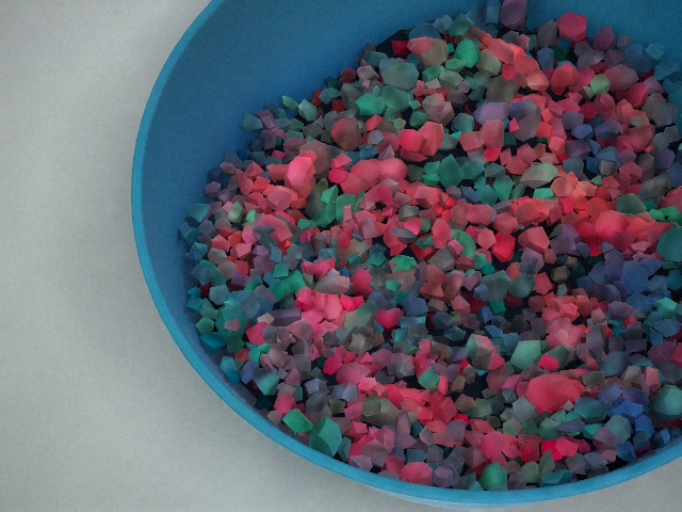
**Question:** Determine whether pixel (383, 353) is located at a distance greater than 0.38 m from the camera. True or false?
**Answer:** True.

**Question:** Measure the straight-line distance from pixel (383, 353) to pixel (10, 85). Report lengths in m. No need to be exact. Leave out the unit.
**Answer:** 0.16

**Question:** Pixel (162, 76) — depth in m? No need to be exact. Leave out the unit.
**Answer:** 0.68

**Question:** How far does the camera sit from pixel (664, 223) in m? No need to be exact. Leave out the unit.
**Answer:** 0.68

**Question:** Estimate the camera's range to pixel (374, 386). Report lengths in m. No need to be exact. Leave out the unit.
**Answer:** 0.65

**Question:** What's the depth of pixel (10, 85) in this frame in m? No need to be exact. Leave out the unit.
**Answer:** 0.76

